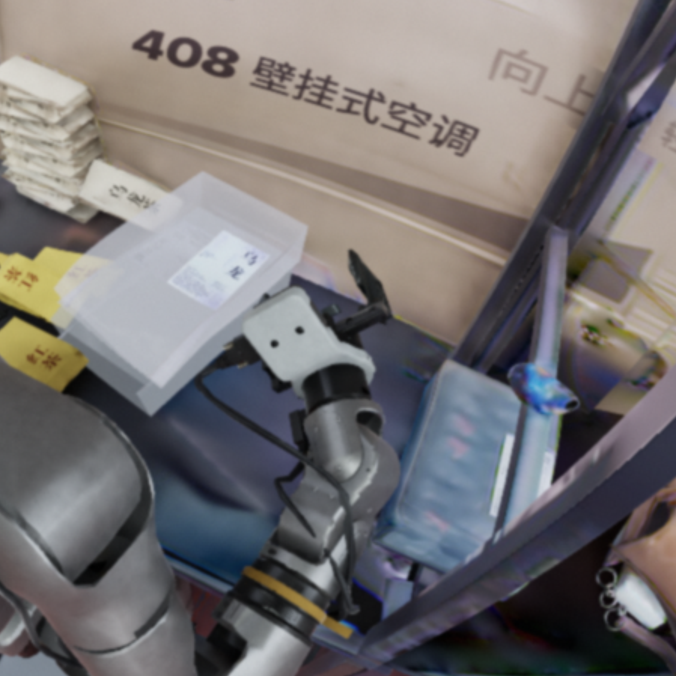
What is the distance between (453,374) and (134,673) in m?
0.470

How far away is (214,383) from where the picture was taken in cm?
62.9

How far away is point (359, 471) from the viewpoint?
0.374 meters

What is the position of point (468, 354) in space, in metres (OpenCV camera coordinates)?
(0.157, 0.020, 0.695)

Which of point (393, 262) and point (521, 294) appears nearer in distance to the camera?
point (521, 294)

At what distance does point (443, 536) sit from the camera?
0.523 m

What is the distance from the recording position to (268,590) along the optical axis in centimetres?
33.9

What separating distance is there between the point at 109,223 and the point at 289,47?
36.2 cm

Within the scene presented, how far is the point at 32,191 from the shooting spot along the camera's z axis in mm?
709

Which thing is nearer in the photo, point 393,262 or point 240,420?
point 240,420

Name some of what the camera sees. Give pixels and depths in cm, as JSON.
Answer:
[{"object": "clear plastic box", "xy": [130, 297], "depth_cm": 52.7}, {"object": "white sachet", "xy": [44, 85], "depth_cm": 60.7}]

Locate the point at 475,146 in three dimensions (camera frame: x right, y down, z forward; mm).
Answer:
(137, -186, 549)

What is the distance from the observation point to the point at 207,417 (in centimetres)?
60.1

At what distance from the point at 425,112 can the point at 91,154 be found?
432 mm

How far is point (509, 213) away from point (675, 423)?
437 mm

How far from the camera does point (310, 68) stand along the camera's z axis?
1.775ft

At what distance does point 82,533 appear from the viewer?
0.209 m
